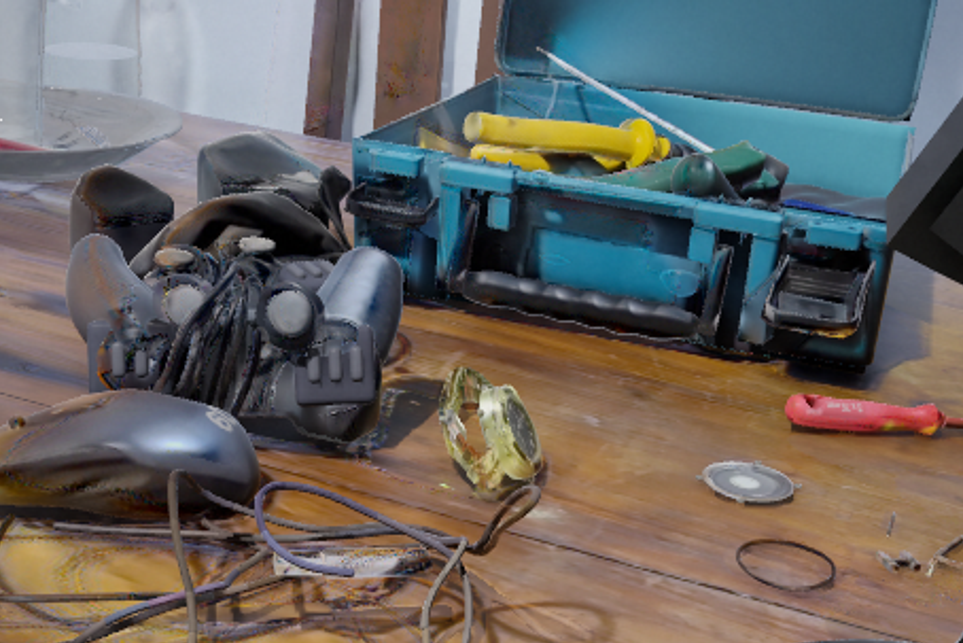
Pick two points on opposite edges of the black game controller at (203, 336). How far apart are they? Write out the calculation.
Physical span ≈ 13.7 cm
Edges: (78, 331), (392, 346)
Apparent span = √((392 - 78)² + (346 - 331)²) = 314 px
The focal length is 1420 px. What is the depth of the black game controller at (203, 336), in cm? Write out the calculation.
Distance = focal length · physical span / apparent span = 1420 · 13.7 / 314 = 62.0 cm
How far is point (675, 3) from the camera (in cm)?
106.2
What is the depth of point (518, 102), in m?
1.091
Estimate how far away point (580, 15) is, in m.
1.084
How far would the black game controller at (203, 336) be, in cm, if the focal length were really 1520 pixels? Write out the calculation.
Distance = focal length · physical span / apparent span = 1520 · 13.7 / 314 = 66.3 cm
